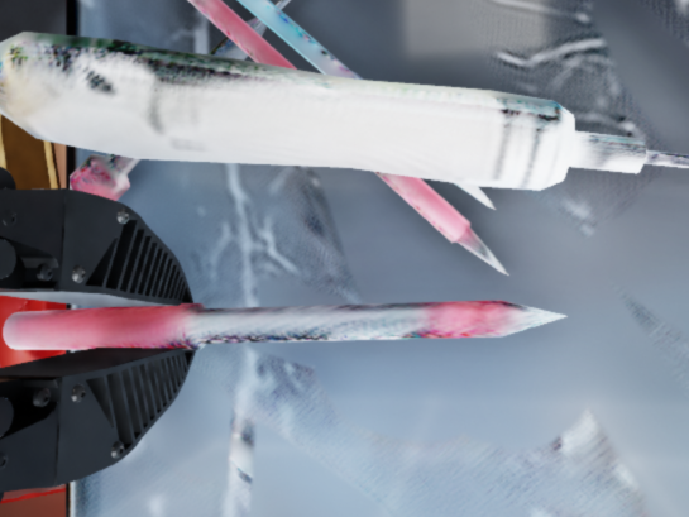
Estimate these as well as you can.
What's the straight distance from the spot at pixel (175, 75) over to the electric screwdriver at pixel (178, 110)?
=> roughly 0.009 m
Does the gap between the lens and the electric screwdriver at pixel (178, 110) exceed 0.09 m?
=> yes
If you measured from the camera, would the spot at pixel (307, 75) or the spot at pixel (86, 460) be closer?
=> the spot at pixel (86, 460)
